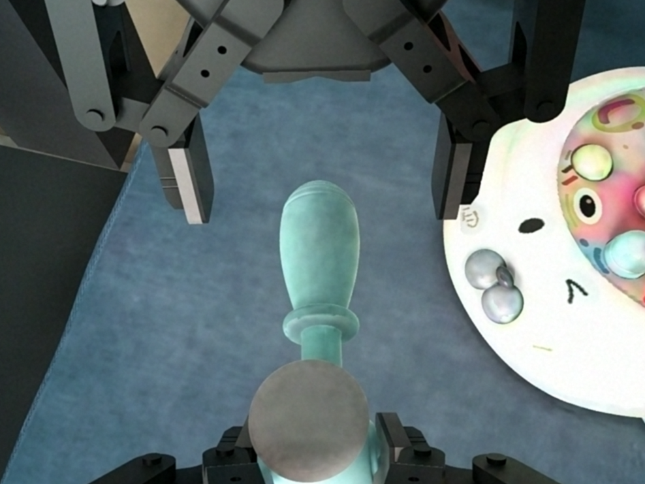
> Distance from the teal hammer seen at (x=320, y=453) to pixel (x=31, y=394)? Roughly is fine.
0.82 m
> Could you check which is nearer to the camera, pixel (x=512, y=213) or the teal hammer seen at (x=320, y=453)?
The teal hammer seen at (x=320, y=453)
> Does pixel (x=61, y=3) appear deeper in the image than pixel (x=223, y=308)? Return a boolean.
False
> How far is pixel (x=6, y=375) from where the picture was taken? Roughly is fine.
0.86 m
